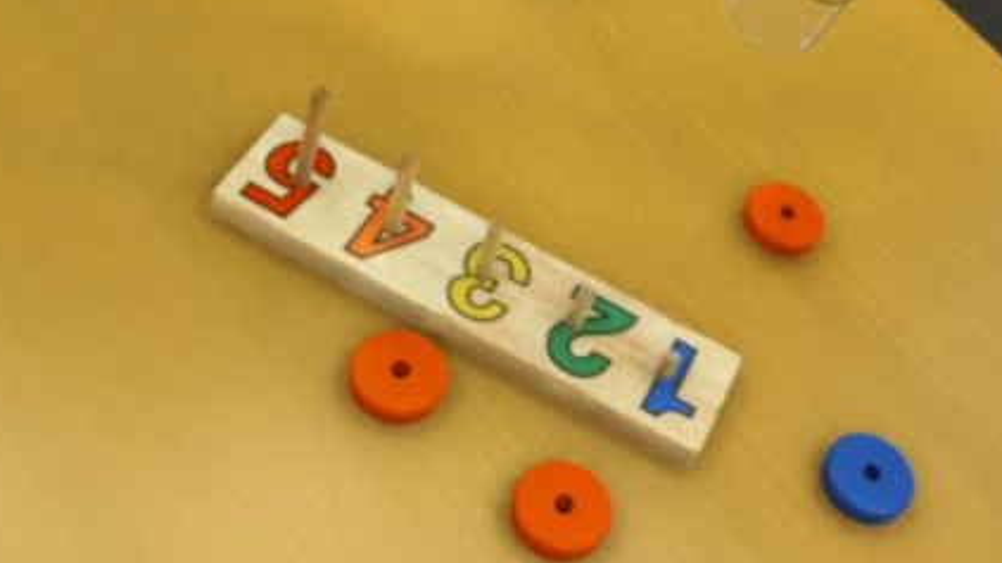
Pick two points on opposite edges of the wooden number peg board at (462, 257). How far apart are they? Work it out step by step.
Actual size ≈ 21.4 cm
Opposite edges: (256, 143), (721, 402)
Size in pixels = √((721 − 256)² + (402 − 143)²) = 532 px
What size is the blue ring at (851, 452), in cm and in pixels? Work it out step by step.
Actual size ≈ 3.8 cm
Opposite edges: (831, 444), (901, 515)
Size in pixels = √((901 − 831)² + (515 − 444)²) = 100 px
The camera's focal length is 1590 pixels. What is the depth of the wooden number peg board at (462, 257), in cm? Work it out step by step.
Depth = focal length × actual size / size in pixels = 1590 × 21.4 / 532 = 64.0 cm
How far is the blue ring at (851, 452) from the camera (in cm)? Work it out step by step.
Depth = focal length × actual size / size in pixels = 1590 × 3.8 / 100 = 60.4 cm
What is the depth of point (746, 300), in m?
0.682
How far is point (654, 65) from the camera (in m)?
0.766
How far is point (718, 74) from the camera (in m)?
0.775
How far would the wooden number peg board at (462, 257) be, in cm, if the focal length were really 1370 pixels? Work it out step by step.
Depth = focal length × actual size / size in pixels = 1370 × 21.4 / 532 = 55.1 cm
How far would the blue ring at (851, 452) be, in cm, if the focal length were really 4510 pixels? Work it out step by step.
Depth = focal length × actual size / size in pixels = 4510 × 3.8 / 100 = 171.4 cm
